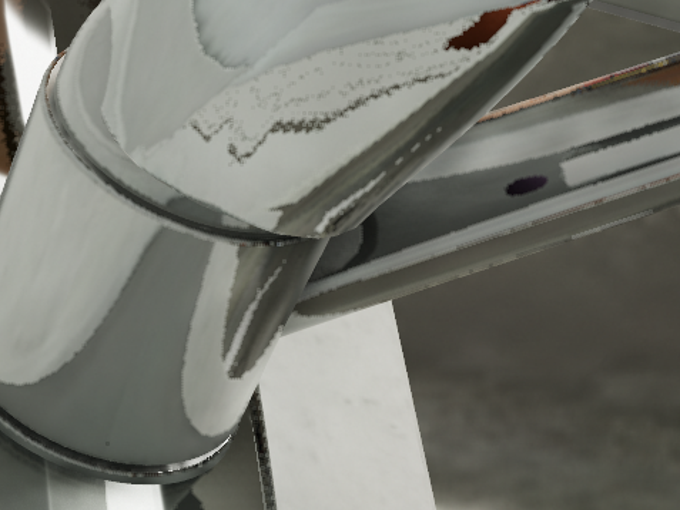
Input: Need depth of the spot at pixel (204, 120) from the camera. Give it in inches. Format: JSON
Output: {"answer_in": 14.1}
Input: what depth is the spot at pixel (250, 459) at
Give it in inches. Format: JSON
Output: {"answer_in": 16.3}
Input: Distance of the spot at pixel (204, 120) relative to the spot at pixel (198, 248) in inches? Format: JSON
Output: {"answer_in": 0.8}
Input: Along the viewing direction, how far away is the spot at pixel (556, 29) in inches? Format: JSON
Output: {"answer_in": 14.3}
